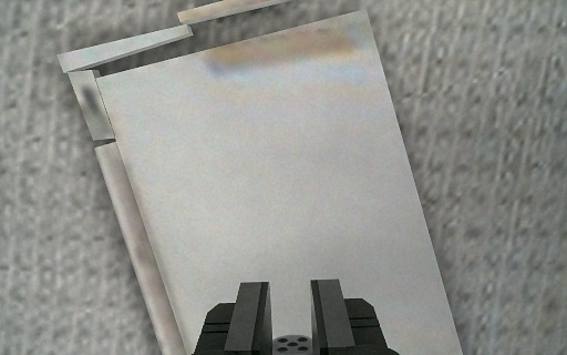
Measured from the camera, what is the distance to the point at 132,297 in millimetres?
226

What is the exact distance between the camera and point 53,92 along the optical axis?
21.5 centimetres

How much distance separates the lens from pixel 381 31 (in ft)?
0.699

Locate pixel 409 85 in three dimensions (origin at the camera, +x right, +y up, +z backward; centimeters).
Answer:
(4.2, 3.1, -21.6)

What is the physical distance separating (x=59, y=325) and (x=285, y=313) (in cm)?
8.0

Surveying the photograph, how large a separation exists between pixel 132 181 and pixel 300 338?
84mm

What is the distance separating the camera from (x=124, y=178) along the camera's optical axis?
0.212 metres

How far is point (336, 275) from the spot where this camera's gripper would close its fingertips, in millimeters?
73

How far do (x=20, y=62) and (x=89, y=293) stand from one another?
0.269 feet

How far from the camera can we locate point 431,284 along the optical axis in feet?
0.731

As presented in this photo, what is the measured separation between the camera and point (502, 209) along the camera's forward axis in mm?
222

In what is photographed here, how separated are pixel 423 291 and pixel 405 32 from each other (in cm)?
8.8

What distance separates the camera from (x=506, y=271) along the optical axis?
0.225 m

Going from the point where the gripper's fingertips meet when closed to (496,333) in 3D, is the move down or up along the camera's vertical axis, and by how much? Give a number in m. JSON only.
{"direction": "down", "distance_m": 0.020}

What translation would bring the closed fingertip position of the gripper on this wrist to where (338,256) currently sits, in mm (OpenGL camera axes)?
(17, 9, -70)

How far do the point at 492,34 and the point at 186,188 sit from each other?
0.372ft

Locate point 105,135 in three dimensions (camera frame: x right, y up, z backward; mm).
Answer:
(-58, 14, -210)

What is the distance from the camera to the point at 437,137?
218mm

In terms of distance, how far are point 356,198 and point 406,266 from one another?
0.030 m

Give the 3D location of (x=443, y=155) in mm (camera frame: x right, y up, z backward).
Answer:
(55, 7, -219)

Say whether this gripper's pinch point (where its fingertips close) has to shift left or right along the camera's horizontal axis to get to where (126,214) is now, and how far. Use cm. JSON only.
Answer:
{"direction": "left", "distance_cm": 5.4}

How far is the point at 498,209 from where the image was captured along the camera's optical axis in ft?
0.729
